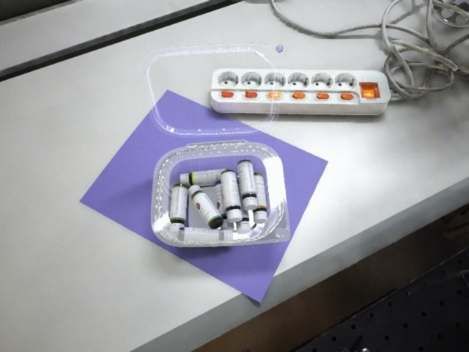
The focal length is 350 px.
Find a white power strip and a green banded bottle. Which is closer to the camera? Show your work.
White power strip: at (374, 86), depth: about 61.7 cm
Green banded bottle: at (211, 211), depth: about 50.7 cm
Compare the depths: 50.7 < 61.7
Closer: green banded bottle
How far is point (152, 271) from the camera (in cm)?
50.8
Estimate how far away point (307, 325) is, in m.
1.136
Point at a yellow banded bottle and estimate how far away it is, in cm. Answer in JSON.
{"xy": [215, 175], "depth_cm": 54.8}
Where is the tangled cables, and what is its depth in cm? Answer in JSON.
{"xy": [454, 67], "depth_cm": 59.7}
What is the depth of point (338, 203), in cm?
55.5
